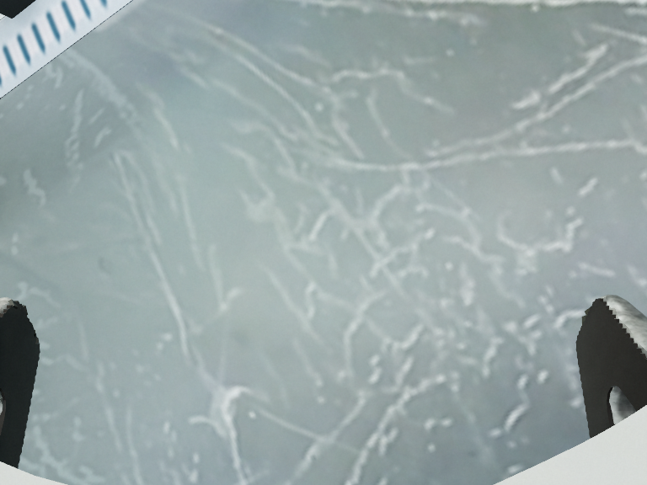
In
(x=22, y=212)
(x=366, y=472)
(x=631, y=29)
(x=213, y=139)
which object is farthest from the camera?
(x=22, y=212)

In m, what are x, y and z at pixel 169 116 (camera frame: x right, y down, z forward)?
(-0.074, -0.061, 0.323)

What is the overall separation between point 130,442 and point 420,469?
0.141m

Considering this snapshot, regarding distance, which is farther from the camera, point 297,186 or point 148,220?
point 148,220

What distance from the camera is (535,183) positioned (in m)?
0.263

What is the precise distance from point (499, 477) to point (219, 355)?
0.432 feet

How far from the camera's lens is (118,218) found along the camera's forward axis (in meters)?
0.330

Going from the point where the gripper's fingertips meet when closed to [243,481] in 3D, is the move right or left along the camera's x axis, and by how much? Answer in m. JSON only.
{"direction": "left", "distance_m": 0.033}

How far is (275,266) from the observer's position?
299 millimetres

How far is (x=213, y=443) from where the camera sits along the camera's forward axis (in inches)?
12.10

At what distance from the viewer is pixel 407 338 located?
27.8 centimetres

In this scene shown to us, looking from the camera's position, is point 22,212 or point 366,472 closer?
point 366,472

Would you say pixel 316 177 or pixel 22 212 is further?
pixel 22 212

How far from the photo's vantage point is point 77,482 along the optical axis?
0.332 meters

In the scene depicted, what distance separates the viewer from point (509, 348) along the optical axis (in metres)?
0.265

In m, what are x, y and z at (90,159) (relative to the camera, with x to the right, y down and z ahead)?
(-0.118, -0.042, 0.338)

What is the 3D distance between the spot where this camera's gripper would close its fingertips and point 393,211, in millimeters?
175

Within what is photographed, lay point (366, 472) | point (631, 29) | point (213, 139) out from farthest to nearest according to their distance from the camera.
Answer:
point (213, 139)
point (366, 472)
point (631, 29)

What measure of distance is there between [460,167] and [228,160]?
0.350 feet

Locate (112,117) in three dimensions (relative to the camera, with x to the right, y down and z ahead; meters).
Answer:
(-0.106, -0.063, 0.334)

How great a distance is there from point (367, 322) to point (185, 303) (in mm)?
89

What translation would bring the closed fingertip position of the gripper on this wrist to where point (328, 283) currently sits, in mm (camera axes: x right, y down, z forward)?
(5, 5, 179)

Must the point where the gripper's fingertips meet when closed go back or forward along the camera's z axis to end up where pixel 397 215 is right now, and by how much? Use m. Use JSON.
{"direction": "forward", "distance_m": 0.170}

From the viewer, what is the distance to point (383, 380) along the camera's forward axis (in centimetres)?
28.1

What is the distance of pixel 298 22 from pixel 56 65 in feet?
0.448

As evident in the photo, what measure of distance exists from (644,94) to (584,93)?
2.1cm

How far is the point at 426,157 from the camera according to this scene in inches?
10.92
